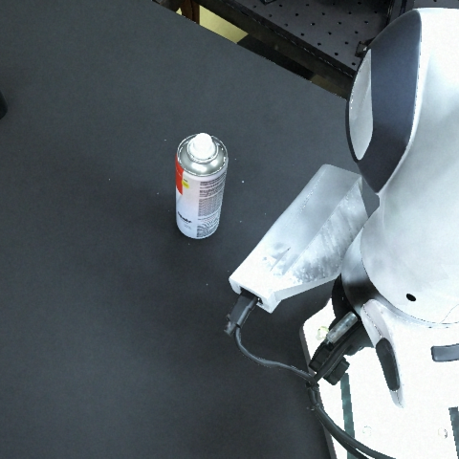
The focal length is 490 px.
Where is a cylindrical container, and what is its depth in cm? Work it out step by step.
Pixel: (207, 162)
Opposite edges: (175, 185), (224, 185)
Size in pixels = 224 - 175 = 49 px
Physical size: about 5.1 cm
Distance from the camera = focal length * physical size / size in pixels = 490 * 5.1 / 49 = 51.0 cm
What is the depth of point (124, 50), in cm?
73.2
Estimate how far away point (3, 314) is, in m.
0.544
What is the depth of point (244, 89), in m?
0.709
